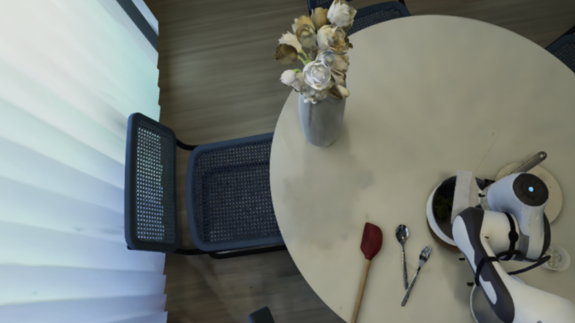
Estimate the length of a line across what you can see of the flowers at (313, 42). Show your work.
Real size ≈ 21.4 cm
Edge pixels: (309, 102), (317, 7)
Apparent size = sqrt((317 - 309)^2 + (102 - 7)^2) = 95 px
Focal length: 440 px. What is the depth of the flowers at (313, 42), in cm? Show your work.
Depth = focal length * real size / apparent size = 440 * 21.4 / 95 = 99.1 cm
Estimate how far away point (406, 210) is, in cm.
138.3
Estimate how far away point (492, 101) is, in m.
1.49
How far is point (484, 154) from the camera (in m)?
1.43
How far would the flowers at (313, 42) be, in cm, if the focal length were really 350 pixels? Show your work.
Depth = focal length * real size / apparent size = 350 * 21.4 / 95 = 78.8 cm
